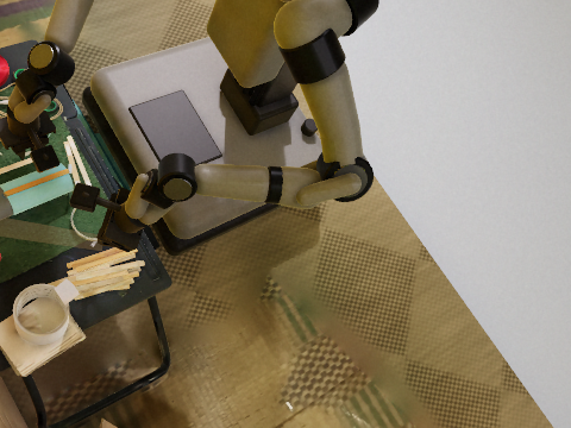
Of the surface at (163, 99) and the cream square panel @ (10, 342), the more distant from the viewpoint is the surface at (163, 99).
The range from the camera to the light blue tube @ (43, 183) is 1.28 meters.
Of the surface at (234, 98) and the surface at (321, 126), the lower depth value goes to the surface at (321, 126).
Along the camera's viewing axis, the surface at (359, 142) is 1.07 meters out.
